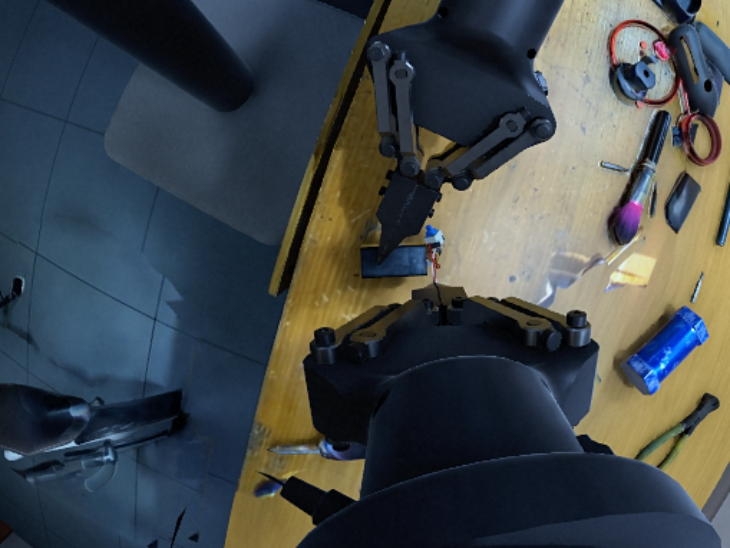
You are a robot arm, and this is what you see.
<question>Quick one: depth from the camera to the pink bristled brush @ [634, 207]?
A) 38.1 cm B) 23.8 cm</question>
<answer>B</answer>
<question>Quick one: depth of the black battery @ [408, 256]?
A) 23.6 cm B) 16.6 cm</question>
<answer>A</answer>
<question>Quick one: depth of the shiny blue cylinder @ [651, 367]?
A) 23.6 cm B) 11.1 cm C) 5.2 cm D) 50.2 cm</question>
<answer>A</answer>
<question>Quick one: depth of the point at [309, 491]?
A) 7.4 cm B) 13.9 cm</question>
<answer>A</answer>
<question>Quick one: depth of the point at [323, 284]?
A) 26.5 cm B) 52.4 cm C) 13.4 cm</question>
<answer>A</answer>
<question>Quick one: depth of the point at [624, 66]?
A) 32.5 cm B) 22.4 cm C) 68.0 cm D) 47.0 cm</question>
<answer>B</answer>
